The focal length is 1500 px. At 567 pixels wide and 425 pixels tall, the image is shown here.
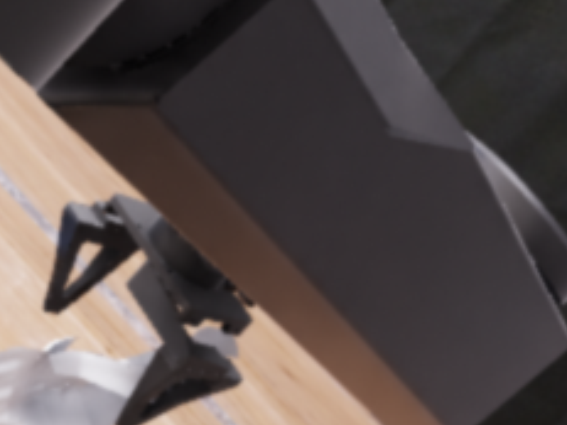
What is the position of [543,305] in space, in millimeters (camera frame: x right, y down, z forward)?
(101, 36, 580)

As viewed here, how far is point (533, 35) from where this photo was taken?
134.9 centimetres

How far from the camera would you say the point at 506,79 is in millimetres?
1359

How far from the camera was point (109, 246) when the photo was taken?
0.967m

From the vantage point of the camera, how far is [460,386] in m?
0.588

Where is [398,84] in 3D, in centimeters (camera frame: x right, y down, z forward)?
(3.3, -3.6, 43.2)

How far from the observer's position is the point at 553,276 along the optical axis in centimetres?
59.2

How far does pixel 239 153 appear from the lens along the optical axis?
0.387 meters

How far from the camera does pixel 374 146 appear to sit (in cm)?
42.4

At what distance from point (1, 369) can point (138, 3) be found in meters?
0.566

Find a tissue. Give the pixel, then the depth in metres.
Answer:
[79,384], 0.945 metres

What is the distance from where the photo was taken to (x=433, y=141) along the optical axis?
44.3 centimetres
